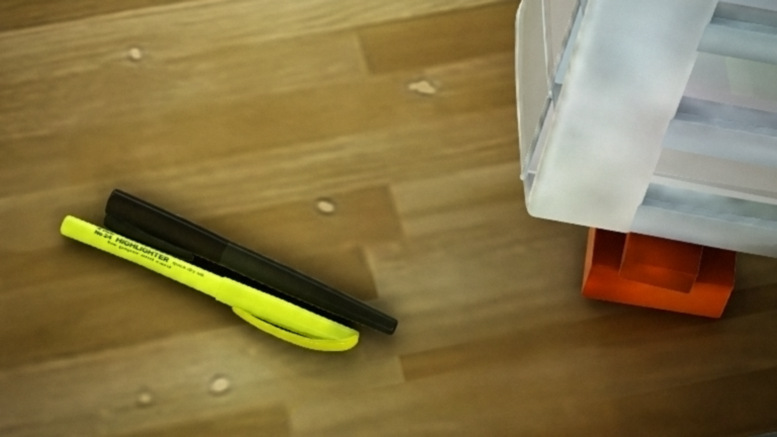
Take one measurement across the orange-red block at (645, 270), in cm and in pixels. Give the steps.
Physical size ≈ 6.4 cm
Edges: (585, 261), (733, 284)
Size in pixels = √((733 − 585)² + (284 − 261)²) = 150 px
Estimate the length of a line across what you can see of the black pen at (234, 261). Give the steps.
Physical size ≈ 13.6 cm
Edges: (105, 206), (395, 331)
Size in pixels = √((395 − 105)² + (331 − 206)²) = 316 px
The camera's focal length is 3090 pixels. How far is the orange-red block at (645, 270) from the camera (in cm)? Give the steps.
Depth = focal length × physical size ÷ size in pixels = 3090 × 6.4 ÷ 150 = 131.8 cm
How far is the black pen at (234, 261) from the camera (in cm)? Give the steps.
Depth = focal length × physical size ÷ size in pixels = 3090 × 13.6 ÷ 316 = 133.0 cm
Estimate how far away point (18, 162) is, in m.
1.351
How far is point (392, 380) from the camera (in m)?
1.320
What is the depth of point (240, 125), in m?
1.368
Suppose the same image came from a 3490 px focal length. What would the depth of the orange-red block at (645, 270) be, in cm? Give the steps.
Depth = focal length × physical size ÷ size in pixels = 3490 × 6.4 ÷ 150 = 148.9 cm
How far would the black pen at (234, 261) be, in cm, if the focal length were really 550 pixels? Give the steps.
Depth = focal length × physical size ÷ size in pixels = 550 × 13.6 ÷ 316 = 23.7 cm
